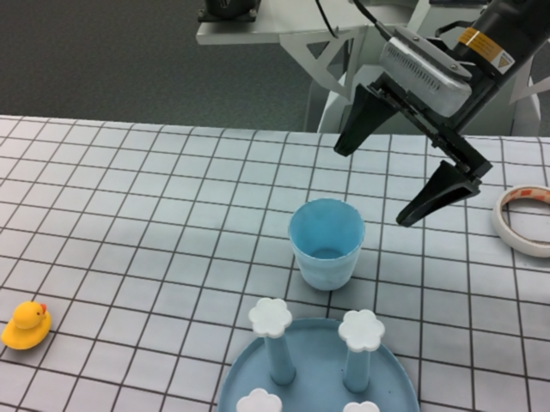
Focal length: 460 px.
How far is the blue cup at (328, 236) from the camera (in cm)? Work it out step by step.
Actual size ≈ 9.5 cm
Opposite edges: (316, 199), (344, 283)
Apparent size = √((344 - 316)² + (283 - 199)²) = 89 px
Depth = focal length × actual size / apparent size = 460 × 9.5 / 89 = 49.1 cm
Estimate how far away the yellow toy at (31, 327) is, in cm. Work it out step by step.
Actual size ≈ 3.8 cm
Opposite edges: (12, 317), (45, 335)
Apparent size = √((45 - 12)² + (335 - 317)²) = 38 px
Depth = focal length × actual size / apparent size = 460 × 3.8 / 38 = 46.0 cm
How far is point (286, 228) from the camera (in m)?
0.561
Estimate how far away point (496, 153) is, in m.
0.603
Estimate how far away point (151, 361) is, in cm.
47.6
